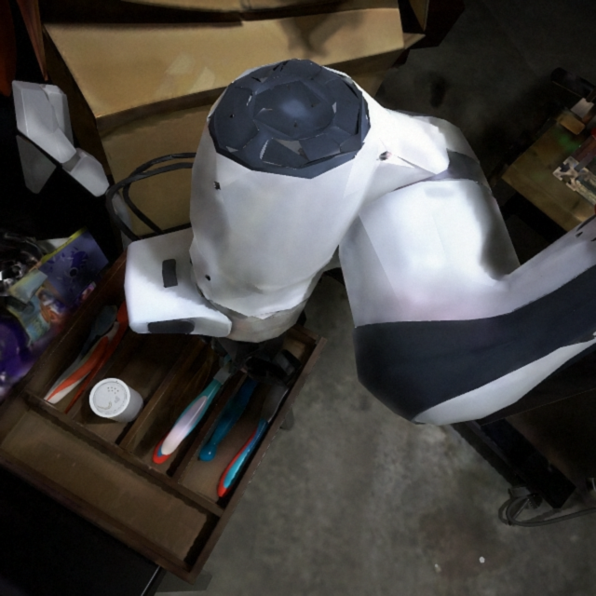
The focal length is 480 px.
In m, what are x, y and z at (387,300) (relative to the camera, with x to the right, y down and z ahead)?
(0.045, 0.001, 0.239)

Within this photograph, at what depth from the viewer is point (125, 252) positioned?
631mm

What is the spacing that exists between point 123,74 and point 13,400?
16.61 inches

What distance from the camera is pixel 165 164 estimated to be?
809 millimetres

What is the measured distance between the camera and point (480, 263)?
0.230 meters

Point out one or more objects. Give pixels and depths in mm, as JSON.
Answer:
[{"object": "turquoise baby spoon", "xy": [196, 415], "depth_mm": 498}, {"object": "blue plastic utensil", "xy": [241, 398], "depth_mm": 605}, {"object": "white shaker container", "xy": [138, 402], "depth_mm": 573}]

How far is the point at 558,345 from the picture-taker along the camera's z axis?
0.200 metres

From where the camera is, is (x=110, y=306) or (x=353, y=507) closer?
(x=110, y=306)

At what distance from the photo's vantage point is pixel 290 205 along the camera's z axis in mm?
211

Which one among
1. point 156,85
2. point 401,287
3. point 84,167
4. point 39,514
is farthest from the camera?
point 84,167

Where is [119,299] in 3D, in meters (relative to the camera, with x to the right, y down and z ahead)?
(-0.241, 0.002, 0.651)

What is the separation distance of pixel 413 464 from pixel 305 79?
1.236 metres

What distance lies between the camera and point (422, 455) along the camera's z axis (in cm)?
129.6

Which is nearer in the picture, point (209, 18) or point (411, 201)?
point (411, 201)

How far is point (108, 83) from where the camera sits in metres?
0.612

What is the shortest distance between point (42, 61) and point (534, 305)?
67.2cm

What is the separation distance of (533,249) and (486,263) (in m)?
1.541

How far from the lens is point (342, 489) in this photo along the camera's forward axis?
48.81 inches
